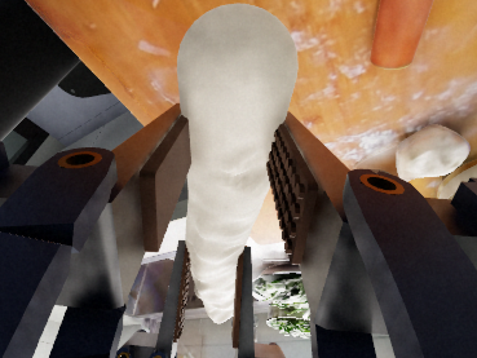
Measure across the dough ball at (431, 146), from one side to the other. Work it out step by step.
Actual size ~ 5.5 cm
Edges: (428, 125), (436, 175)
Apparent size = sqrt((436 - 428)**2 + (175 - 125)**2) = 51 px
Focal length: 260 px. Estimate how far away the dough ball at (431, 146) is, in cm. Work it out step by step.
Depth = focal length * actual size / apparent size = 260 * 5.5 / 51 = 28.0 cm
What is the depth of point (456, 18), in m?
0.199
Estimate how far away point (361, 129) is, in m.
0.280
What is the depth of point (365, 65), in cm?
23.0
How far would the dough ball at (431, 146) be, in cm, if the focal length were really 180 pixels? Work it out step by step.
Depth = focal length * actual size / apparent size = 180 * 5.5 / 51 = 19.4 cm
